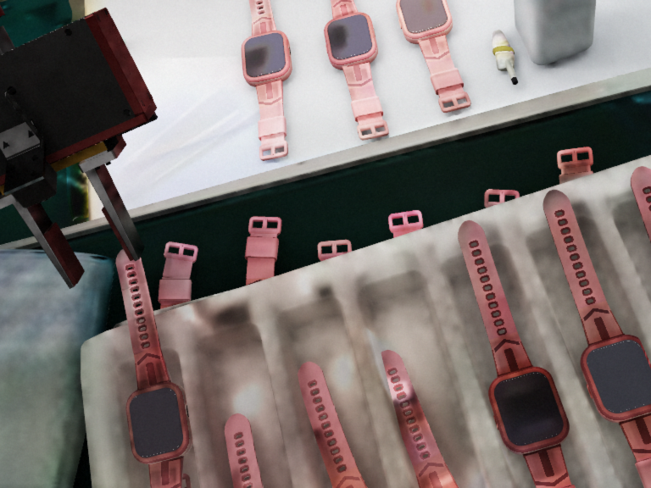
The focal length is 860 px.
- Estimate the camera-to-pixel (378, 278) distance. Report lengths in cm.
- 60.5 centimetres
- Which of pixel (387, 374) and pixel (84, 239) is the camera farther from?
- Pixel (84, 239)
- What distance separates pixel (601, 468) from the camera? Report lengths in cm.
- 51.8 centimetres
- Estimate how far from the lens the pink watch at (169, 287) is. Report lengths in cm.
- 66.9 centimetres
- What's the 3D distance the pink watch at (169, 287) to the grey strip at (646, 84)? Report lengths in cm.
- 40.7 centimetres
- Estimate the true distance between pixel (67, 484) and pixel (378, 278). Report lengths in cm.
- 27.9 centimetres
